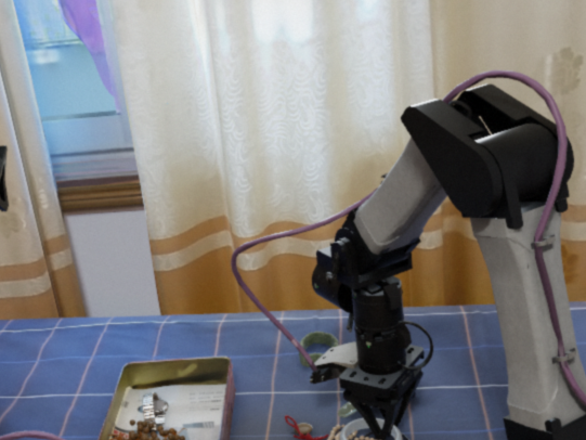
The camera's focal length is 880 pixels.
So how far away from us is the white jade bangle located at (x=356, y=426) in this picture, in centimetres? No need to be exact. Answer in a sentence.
I'd say 109 cm.
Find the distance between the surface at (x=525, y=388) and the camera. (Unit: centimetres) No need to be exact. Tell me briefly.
Around 79 cm.
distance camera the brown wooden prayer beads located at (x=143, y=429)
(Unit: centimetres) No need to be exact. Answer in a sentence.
The brown wooden prayer beads located at (x=143, y=429) sit about 110 cm away.
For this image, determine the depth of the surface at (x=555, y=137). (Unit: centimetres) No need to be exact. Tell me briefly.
Depth: 77 cm.
